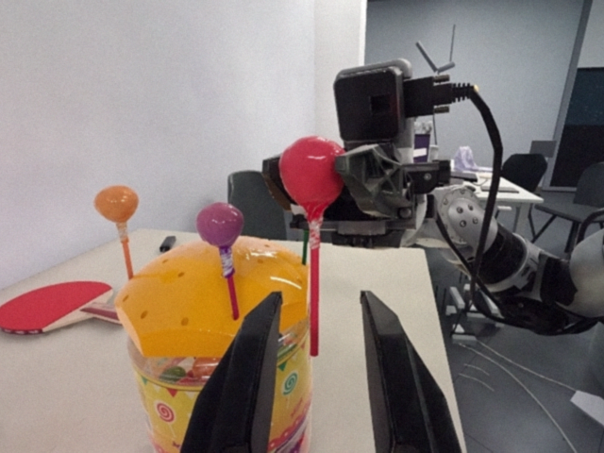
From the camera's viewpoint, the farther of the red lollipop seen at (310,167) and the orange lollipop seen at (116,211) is the orange lollipop.
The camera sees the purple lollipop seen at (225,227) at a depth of 17.8 cm.
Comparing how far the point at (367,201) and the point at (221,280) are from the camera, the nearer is the point at (367,201).
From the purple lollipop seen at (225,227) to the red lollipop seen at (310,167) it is 7.9 cm.
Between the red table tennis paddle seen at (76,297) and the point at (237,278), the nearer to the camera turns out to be the point at (237,278).
